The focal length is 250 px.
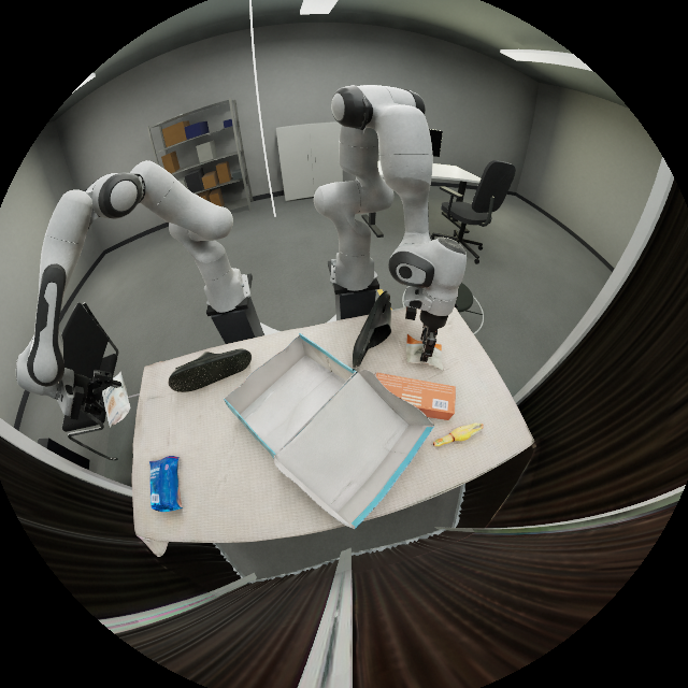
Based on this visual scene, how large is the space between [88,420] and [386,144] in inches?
65.45

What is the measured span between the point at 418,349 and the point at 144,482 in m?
0.90

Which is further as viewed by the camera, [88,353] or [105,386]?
[88,353]

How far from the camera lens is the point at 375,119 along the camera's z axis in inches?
14.41

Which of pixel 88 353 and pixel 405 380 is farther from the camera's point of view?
pixel 88 353

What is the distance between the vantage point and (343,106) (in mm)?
351

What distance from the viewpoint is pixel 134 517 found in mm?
417

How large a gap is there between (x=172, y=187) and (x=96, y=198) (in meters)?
0.21

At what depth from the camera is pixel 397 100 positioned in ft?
1.15

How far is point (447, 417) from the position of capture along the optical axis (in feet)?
1.99

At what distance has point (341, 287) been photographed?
0.93 meters

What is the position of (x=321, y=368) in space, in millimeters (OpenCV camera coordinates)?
(-63, 69, 726)

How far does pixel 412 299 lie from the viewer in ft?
1.96

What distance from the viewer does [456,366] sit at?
28.53 inches

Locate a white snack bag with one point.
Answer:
(118, 396)

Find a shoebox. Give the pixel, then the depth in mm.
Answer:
(325, 398), 667 mm

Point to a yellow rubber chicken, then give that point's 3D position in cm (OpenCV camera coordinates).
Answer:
(462,435), at (29.9, 23.1, 56.6)

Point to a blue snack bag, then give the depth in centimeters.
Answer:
(163, 467), 49.7 centimeters

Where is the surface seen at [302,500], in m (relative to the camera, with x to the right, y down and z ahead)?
(-0.095, 0.359, 0.504)

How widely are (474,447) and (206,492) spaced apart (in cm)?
69.4

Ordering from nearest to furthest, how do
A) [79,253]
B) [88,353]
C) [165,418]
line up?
[79,253], [165,418], [88,353]
